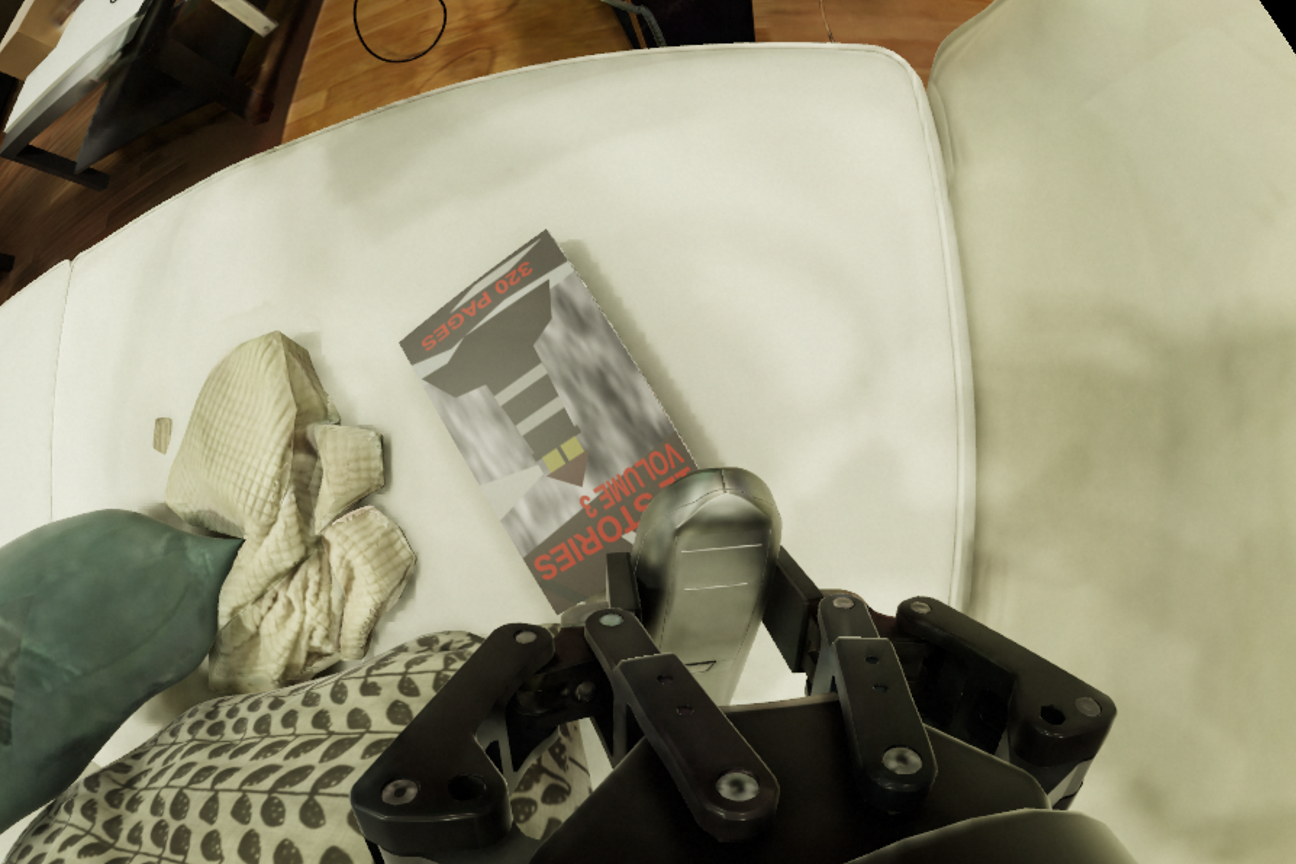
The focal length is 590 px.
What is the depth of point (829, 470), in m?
0.287
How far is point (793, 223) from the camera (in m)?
0.273
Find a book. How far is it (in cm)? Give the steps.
Pixel: (516, 425)
Edges: (471, 471), (640, 369)
Size in the image = √((640 - 471)² + (471 - 369)²) = 197 px
Actual size ≈ 10.2 cm
Distance from the camera = focal length × actual size / size in the image = 590 × 10.2 / 197 = 30.5 cm
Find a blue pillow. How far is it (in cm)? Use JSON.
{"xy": [10, 663], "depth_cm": 20.8}
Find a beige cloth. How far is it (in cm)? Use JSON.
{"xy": [248, 473], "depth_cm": 31.3}
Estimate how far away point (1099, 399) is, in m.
0.184
